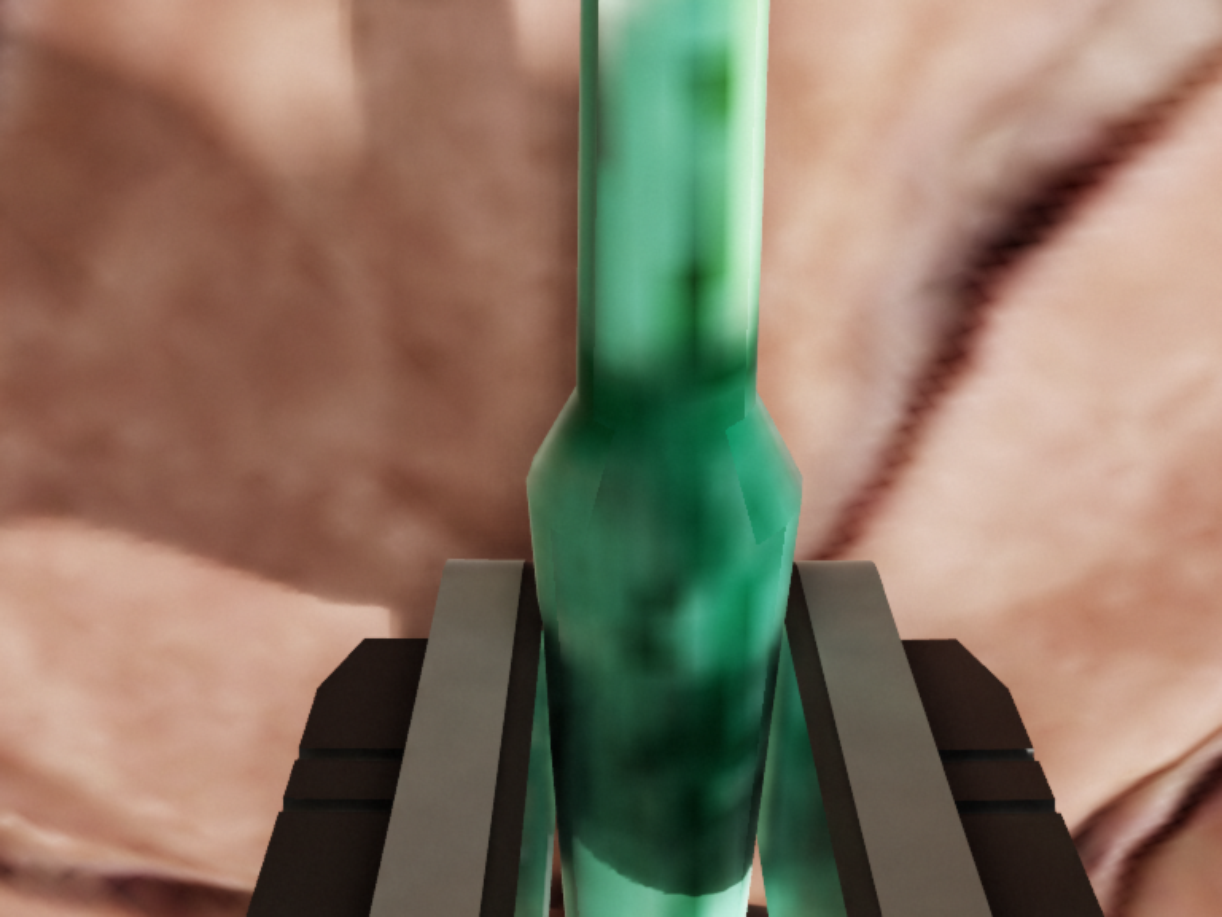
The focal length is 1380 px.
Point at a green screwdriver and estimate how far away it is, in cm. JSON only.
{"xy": [665, 230], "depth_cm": 6.6}
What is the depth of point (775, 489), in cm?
7.6
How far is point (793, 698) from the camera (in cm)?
7.9
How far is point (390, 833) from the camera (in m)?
0.067
